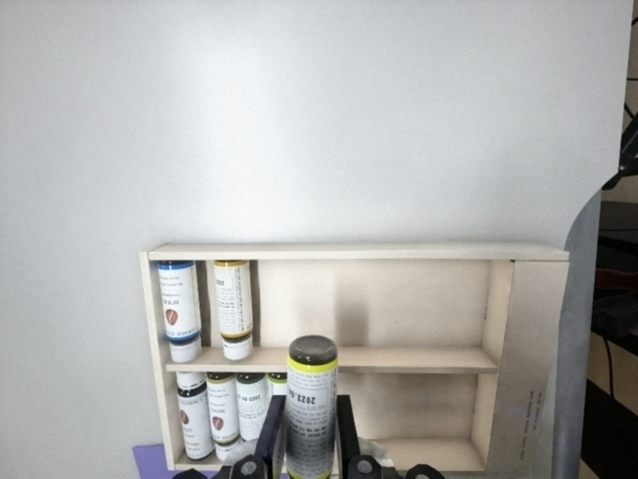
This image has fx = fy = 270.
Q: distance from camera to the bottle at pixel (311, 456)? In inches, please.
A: ~4.8 inches
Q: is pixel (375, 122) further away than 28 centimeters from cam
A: No
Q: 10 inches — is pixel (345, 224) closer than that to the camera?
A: Yes
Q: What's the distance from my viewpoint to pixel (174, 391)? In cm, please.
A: ~21.7 centimeters
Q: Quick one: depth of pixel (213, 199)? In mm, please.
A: ~202 millimeters
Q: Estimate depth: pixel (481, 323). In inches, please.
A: ~8.5 inches
